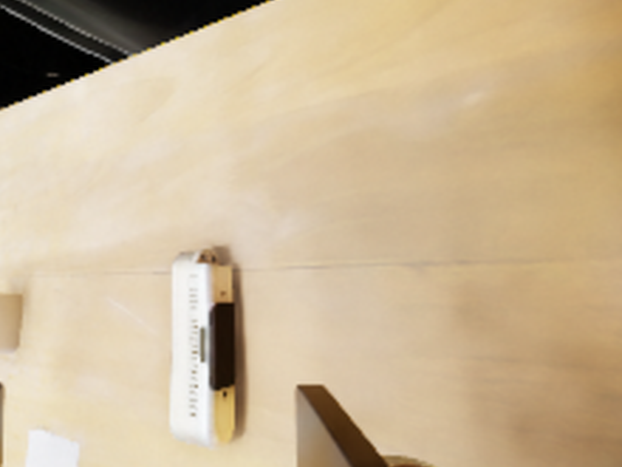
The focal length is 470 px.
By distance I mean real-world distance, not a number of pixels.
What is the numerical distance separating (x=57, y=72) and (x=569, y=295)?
1.091 ft

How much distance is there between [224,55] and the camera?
0.268 meters

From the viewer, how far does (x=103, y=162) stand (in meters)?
0.299

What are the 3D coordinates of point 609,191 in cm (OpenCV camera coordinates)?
(9.3, -2.0, 20.1)

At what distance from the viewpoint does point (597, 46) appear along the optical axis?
205mm

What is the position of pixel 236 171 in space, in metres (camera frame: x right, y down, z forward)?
(-0.044, -0.036, 0.258)

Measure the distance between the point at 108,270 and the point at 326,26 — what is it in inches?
7.63

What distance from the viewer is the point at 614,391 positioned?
198 millimetres

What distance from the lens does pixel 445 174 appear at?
0.722 ft

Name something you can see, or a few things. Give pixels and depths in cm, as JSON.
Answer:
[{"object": "small silver bar", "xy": [207, 321], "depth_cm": 22.8}]

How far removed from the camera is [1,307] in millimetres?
296

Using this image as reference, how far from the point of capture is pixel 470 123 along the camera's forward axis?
21.8cm

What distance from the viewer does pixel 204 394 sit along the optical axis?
0.735ft
